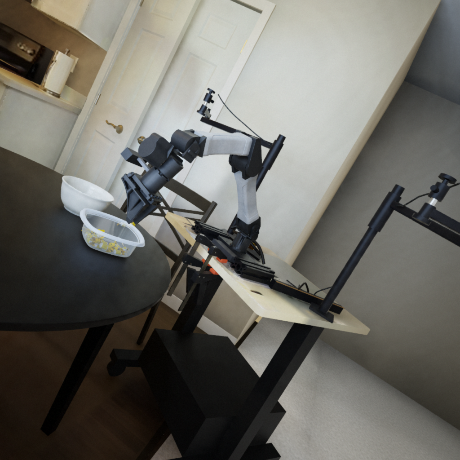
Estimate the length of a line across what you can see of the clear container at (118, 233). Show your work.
Real span ≈ 16.5 cm
Opposite edges: (83, 225), (144, 245)
Apparent span = √((144 - 83)² + (245 - 225)²) = 64 px
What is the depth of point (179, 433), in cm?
135.4
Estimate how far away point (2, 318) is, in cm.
54.9
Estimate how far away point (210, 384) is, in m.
1.477
